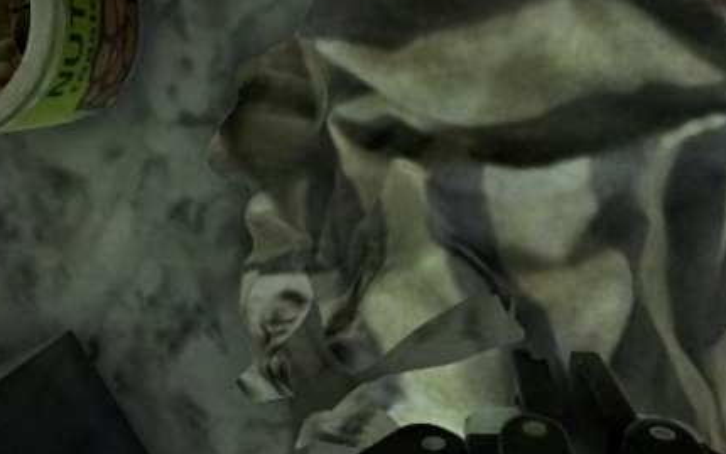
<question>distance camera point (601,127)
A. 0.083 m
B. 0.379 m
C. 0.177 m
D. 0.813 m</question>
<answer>C</answer>
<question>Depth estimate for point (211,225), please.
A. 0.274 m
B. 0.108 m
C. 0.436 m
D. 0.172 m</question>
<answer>A</answer>
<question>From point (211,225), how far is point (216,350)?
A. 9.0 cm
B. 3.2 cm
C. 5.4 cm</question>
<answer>C</answer>
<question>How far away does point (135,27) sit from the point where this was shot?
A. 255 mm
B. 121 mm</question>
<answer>A</answer>
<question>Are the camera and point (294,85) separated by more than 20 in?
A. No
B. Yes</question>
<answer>A</answer>
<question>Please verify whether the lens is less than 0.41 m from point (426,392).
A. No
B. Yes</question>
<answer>B</answer>
